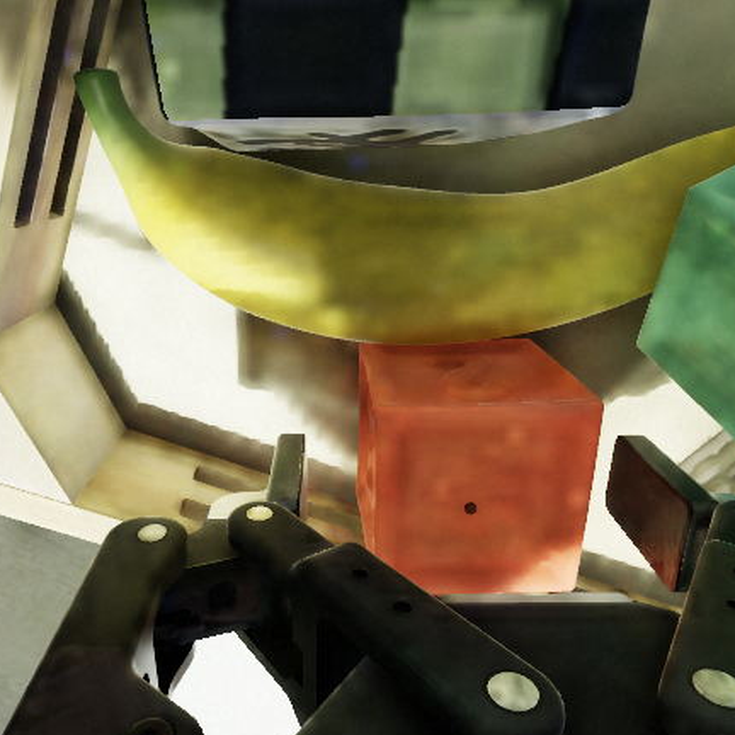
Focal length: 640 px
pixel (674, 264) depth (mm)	154
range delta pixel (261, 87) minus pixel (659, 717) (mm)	27
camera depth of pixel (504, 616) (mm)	94
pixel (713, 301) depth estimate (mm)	150
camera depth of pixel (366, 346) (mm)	190
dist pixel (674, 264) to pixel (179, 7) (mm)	118
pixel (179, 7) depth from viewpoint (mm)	99
